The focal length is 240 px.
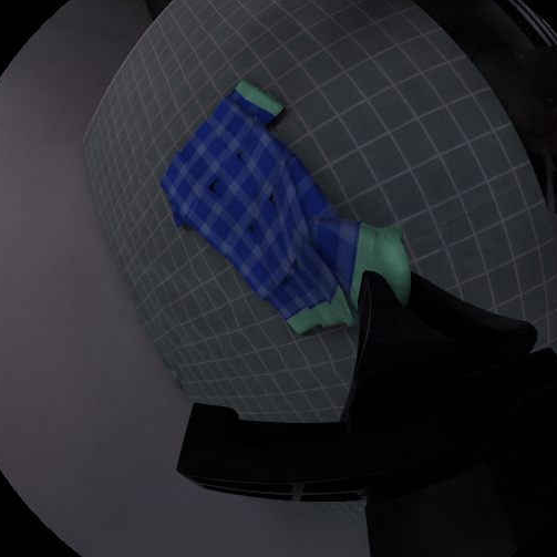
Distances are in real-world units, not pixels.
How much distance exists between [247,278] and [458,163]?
1.000ft

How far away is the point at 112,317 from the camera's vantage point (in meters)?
0.507

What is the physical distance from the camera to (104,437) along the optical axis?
367mm

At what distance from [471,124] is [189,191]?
1.214ft

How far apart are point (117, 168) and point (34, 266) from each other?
305 millimetres

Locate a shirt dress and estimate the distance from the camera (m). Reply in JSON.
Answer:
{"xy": [238, 166], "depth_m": 0.280}

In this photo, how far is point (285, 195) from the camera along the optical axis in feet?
0.725

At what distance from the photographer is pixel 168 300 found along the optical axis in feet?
1.544

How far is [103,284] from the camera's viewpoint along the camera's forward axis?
514mm

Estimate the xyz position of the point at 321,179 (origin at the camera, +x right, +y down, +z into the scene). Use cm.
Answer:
(4.9, -11.4, 26.5)

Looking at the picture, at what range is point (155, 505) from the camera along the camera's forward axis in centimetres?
35.7

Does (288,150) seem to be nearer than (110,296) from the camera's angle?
Yes

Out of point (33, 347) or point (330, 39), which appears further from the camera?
point (33, 347)

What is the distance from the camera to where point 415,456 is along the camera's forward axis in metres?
0.028

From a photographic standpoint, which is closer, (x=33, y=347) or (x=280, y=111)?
(x=280, y=111)

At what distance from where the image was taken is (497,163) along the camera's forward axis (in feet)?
0.538

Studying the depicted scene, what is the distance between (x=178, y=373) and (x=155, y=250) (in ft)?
1.033

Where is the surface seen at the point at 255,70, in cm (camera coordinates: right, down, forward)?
(-3.8, -28.5, 25.0)
